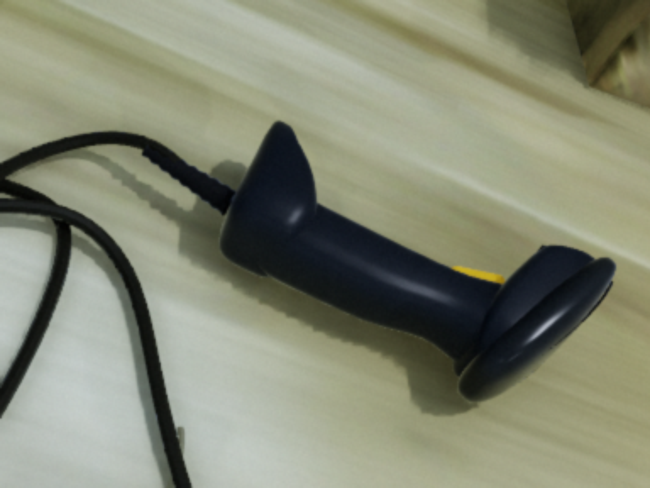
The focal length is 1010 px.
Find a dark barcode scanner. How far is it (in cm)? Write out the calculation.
Pixel: (310, 244)
Edge pixels: (171, 176), (565, 340)
Size in the image = √((565 − 171)² + (340 − 176)²) = 427 px
Physical size ≈ 17.8 cm
Distance from the camera = focal length × physical size ÷ size in the image = 1010 × 17.8 ÷ 427 = 42.1 cm
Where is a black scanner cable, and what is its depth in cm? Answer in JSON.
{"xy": [180, 476], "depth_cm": 35.4}
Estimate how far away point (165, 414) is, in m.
0.365
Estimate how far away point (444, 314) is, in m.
0.421
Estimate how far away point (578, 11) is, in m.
0.695
